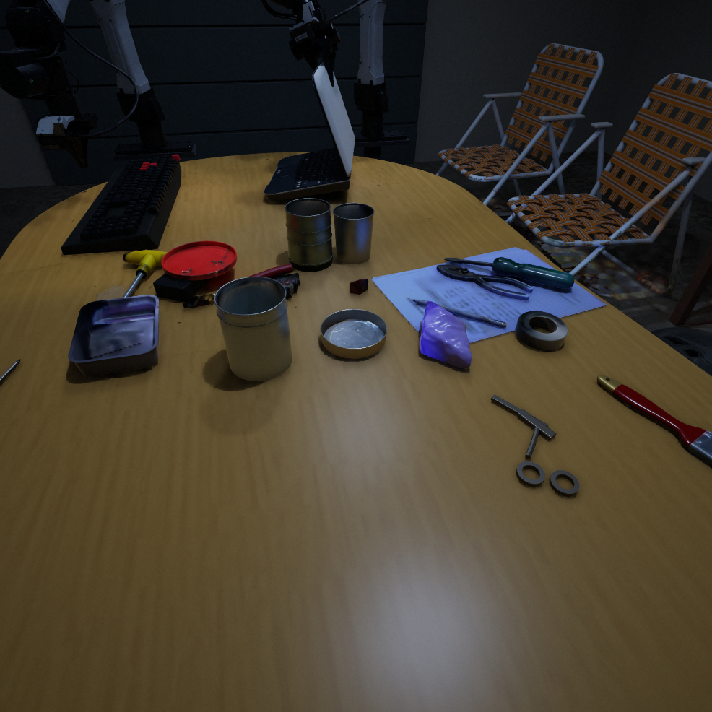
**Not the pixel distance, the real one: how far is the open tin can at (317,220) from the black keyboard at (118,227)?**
It's about 384 mm.

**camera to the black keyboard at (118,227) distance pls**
Looks like 830 mm.

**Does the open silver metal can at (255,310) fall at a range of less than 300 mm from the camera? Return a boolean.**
False

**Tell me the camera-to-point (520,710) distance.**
About 322 mm from the camera.

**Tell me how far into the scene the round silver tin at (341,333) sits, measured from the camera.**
The camera is 651 mm from the round silver tin at (341,333).

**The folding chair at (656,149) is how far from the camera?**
Maybe 1812 mm.

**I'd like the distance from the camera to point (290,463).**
Approximately 481 mm.

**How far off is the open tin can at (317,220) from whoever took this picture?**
I'd estimate 734 mm.

